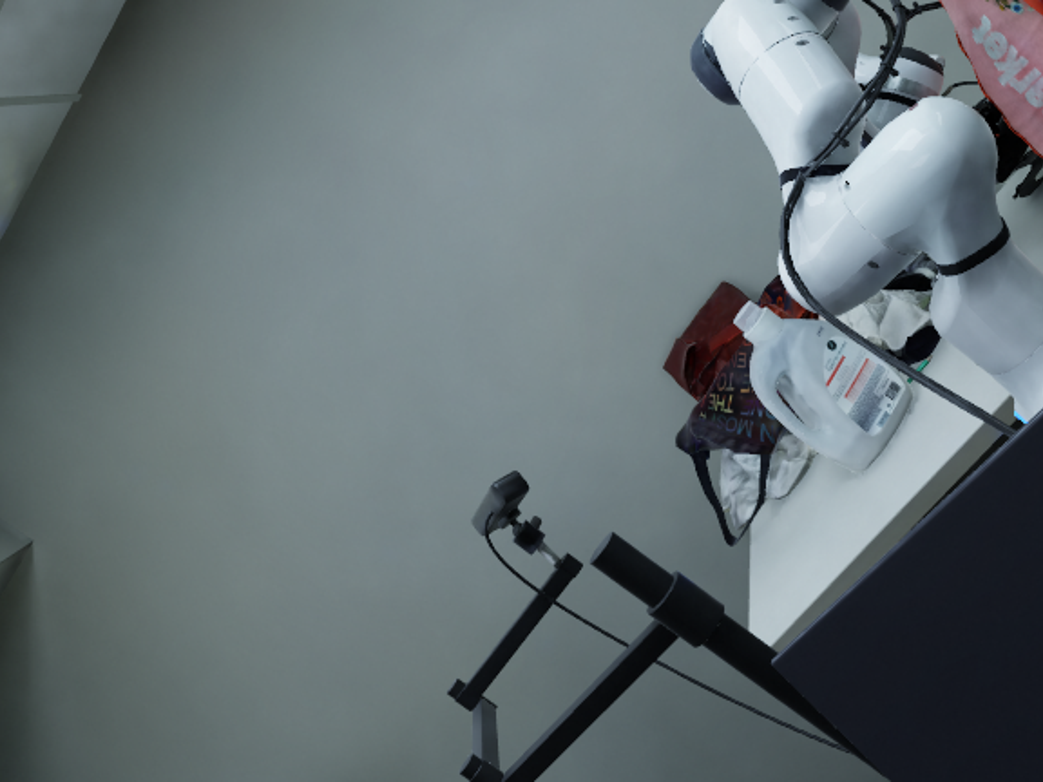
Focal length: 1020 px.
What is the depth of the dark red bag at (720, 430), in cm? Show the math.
Physical size ≈ 16.8 cm
Edge pixels: (691, 412), (769, 462)
Size in pixels = sqrt((769 - 691)^2 + (462 - 412)^2) = 93 px
Depth = focal length * physical size / size in pixels = 1020 * 16.8 / 93 = 184.3 cm
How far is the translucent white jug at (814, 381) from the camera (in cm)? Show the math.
Physical size ≈ 27.8 cm
Edge pixels: (744, 333), (892, 434)
Size in pixels = sqrt((892 - 744)^2 + (434 - 333)^2) = 179 px
Depth = focal length * physical size / size in pixels = 1020 * 27.8 / 179 = 158.4 cm
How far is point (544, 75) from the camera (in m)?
1.997
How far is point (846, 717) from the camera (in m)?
0.688
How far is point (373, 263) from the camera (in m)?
2.146
